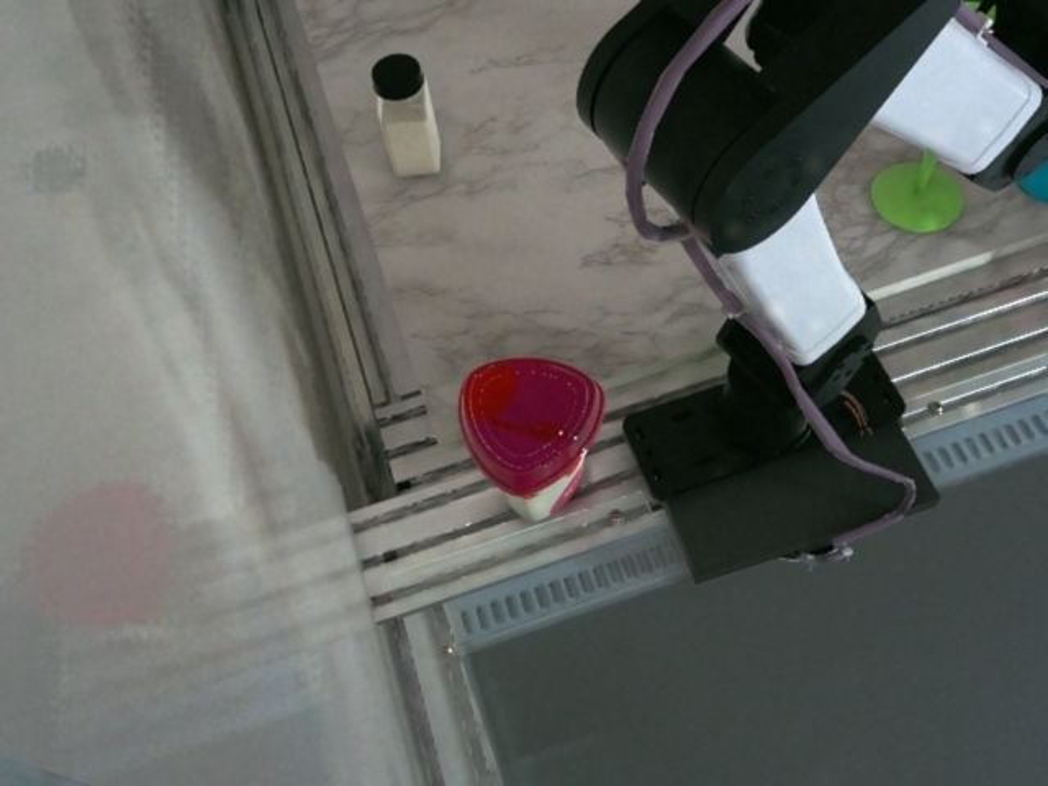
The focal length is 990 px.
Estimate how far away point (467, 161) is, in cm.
91.3
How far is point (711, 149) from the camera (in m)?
0.374
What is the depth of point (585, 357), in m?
0.797
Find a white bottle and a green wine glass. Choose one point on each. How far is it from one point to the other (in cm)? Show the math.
White bottle: at (405, 130), depth ≈ 85.8 cm
Green wine glass: at (934, 202), depth ≈ 83.7 cm
Offset across the image ≈ 45.4 cm
Depth offset = 85.8 − 83.7 = 2.1 cm
Straight-line distance = √(offset across the image² + depth offset²) = √(45.4² + 2.1²) = 45.4 cm
